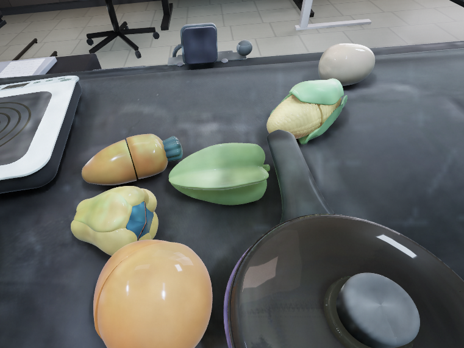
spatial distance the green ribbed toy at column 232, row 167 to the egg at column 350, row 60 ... 0.191 m.
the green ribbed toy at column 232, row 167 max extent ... 0.075 m.
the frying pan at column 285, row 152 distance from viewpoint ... 0.205 m.
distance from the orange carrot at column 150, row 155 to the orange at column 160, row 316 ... 0.128 m.
